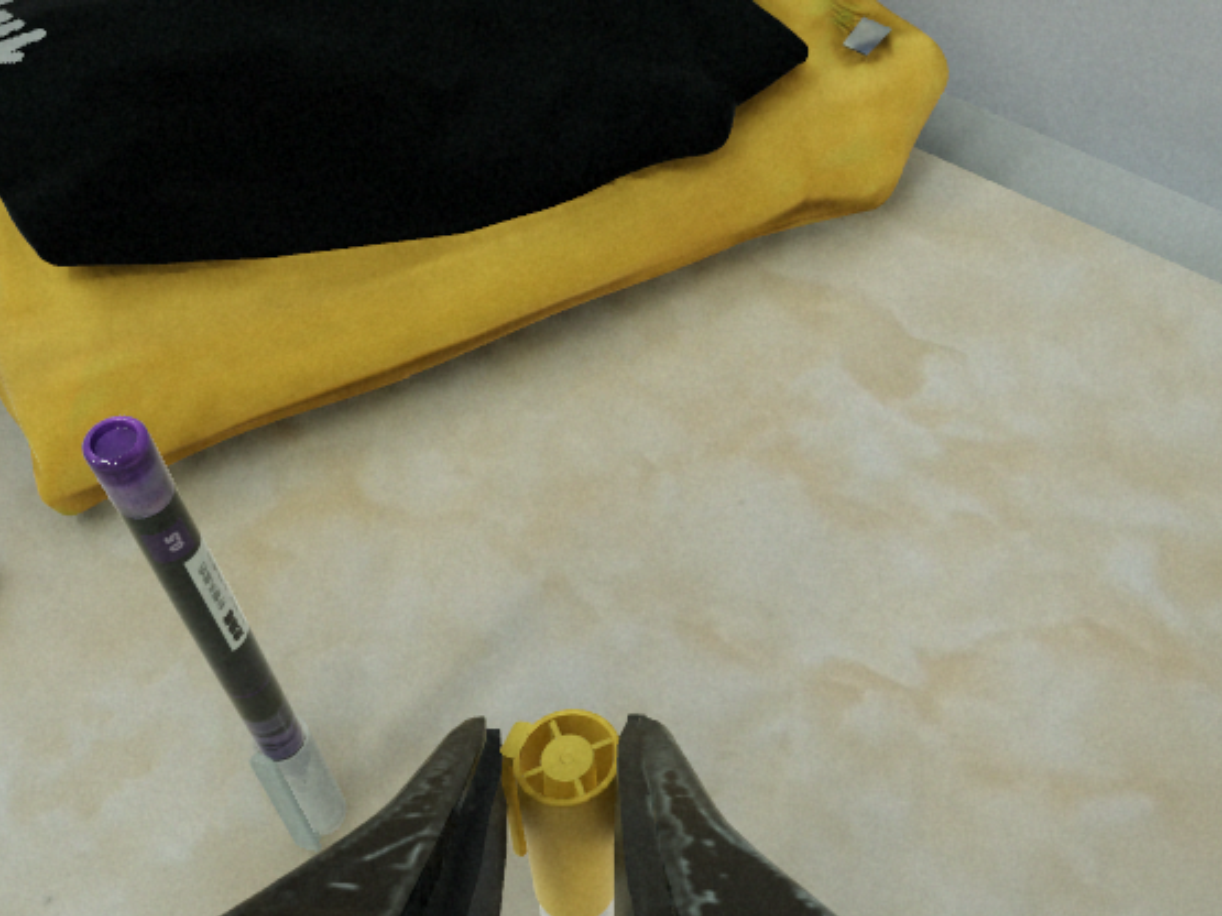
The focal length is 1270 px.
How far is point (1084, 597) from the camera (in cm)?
31.6
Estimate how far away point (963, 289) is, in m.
0.374
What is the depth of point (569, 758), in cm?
13.7
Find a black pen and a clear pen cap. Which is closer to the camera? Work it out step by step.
Black pen: at (133, 445), depth ≈ 18.4 cm
Clear pen cap: at (307, 802), depth ≈ 28.0 cm
Depths: 18.4 < 28.0
Answer: black pen
